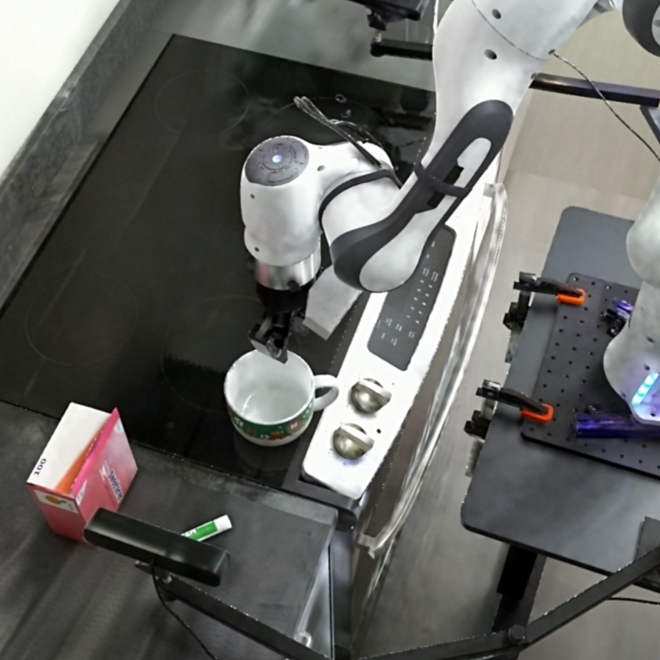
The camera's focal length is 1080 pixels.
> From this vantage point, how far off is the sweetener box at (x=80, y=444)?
It's about 4.4 feet away.
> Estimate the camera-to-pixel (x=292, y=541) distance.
The camera is 4.6 feet from pixel (x=292, y=541).
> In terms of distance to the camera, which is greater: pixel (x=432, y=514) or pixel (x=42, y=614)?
Pixel (x=432, y=514) is farther.
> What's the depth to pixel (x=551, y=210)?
Looks like 9.6 feet.
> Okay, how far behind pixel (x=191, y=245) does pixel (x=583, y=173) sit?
That's about 4.3 feet.
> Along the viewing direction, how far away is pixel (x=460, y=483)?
Somewhere near 8.1 feet.
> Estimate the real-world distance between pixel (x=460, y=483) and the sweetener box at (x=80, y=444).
The distance is about 4.3 feet.
